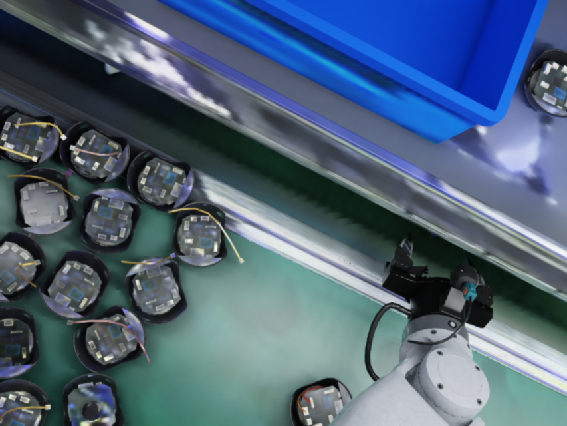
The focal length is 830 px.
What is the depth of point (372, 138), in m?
0.908
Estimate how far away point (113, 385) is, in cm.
97.9
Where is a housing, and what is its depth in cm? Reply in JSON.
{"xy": [217, 211], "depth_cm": 104.6}
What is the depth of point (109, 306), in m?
1.011
